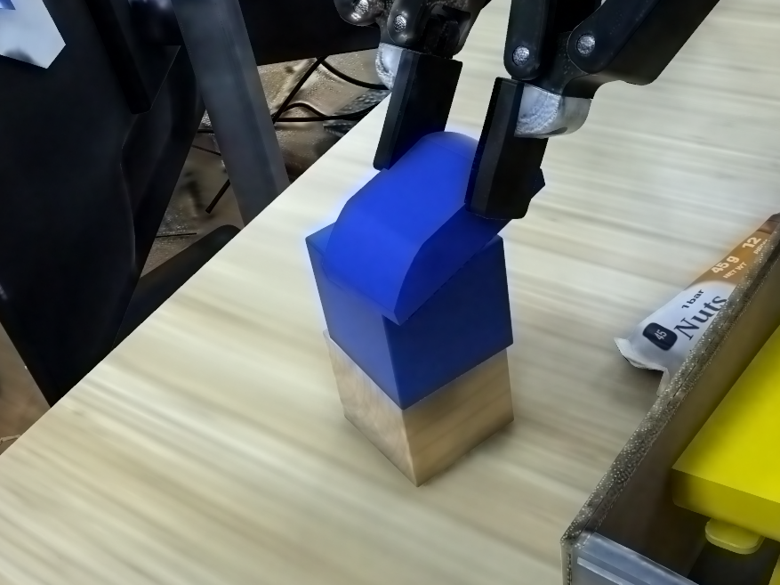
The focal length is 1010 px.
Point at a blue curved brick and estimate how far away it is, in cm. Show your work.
Location: (394, 276)
Edges: (372, 178), (460, 269)
Size in pixels = sqrt((460 - 372)**2 + (269 - 178)**2) = 127 px
Physical size ~ 3.8 cm
Distance from the camera = focal length * physical size / size in pixels = 1010 * 3.8 / 127 = 30.2 cm
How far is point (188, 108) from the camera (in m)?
0.93
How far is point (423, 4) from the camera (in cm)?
28.8
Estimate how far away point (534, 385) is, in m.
0.42
